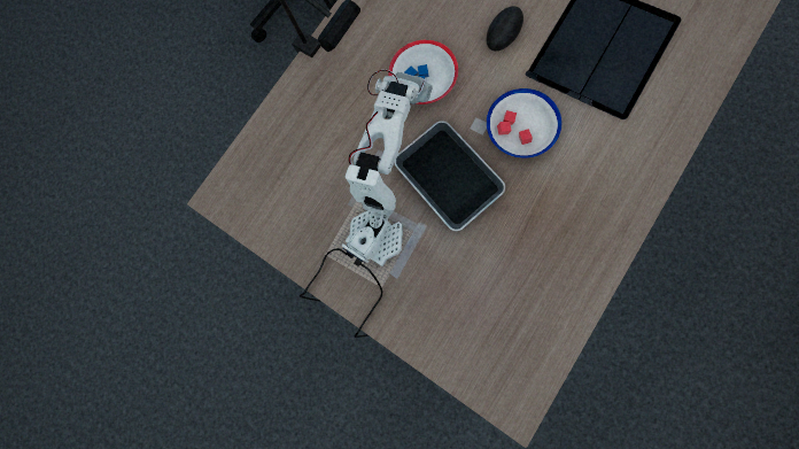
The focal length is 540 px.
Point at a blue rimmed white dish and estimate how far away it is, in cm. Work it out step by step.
Pixel: (545, 120)
Opposite edges: (486, 123), (561, 123)
Apparent span = 561 - 486 = 75 px
Physical span ~ 14.1 cm
Distance from the camera = focal length * physical span / apparent span = 540 * 14.1 / 75 = 101.5 cm
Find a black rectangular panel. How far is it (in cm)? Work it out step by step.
Pixel: (623, 53)
Opposite edges: (558, 21), (652, 73)
Apparent span = sqrt((652 - 558)**2 + (73 - 21)**2) = 107 px
Physical span ~ 21.4 cm
Distance from the camera = focal length * physical span / apparent span = 540 * 21.4 / 107 = 108.0 cm
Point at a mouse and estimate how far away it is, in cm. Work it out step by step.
Pixel: (503, 36)
Opposite edges: (490, 49), (518, 7)
Apparent span = sqrt((518 - 490)**2 + (49 - 7)**2) = 50 px
Physical span ~ 10.4 cm
Distance from the camera = focal length * physical span / apparent span = 540 * 10.4 / 50 = 112.3 cm
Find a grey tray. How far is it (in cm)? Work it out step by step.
Pixel: (498, 182)
Opposite edges: (417, 137), (482, 211)
Apparent span = sqrt((482 - 417)**2 + (211 - 137)**2) = 98 px
Physical span ~ 19.3 cm
Distance from the camera = focal length * physical span / apparent span = 540 * 19.3 / 98 = 106.3 cm
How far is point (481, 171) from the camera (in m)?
1.057
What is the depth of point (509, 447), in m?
1.581
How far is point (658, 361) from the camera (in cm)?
159.1
